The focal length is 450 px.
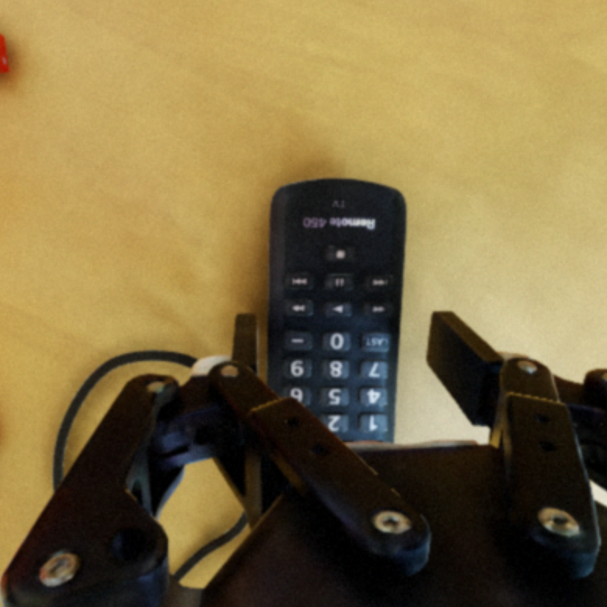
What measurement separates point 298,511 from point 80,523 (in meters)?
0.04

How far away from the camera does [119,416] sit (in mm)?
97

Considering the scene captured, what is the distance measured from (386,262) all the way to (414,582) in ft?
0.37

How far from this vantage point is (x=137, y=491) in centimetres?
9.3

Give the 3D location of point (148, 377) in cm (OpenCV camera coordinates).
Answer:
(-4.0, 1.8, 11.3)

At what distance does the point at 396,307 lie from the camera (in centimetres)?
17.2

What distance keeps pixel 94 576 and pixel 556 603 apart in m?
0.07

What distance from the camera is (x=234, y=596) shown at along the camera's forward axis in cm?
6.8

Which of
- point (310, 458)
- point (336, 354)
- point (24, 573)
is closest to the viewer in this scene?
point (24, 573)

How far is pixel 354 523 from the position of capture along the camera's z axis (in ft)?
0.24

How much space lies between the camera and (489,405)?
138 mm

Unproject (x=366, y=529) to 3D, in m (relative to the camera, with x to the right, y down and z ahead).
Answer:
(0.009, 0.033, 0.071)

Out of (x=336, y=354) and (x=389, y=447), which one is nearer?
(x=389, y=447)

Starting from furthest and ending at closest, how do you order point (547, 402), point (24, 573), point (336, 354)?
point (336, 354) > point (547, 402) > point (24, 573)

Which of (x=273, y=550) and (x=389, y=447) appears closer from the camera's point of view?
(x=273, y=550)

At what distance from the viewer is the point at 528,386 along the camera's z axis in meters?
0.12

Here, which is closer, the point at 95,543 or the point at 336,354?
the point at 95,543

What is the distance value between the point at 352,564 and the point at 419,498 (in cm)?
1.9

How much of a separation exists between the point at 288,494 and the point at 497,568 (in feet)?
0.11

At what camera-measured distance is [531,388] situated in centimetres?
11.8

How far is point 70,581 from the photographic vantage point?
0.209 ft

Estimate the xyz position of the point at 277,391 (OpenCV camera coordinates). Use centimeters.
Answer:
(-1.1, 3.2, 17.3)
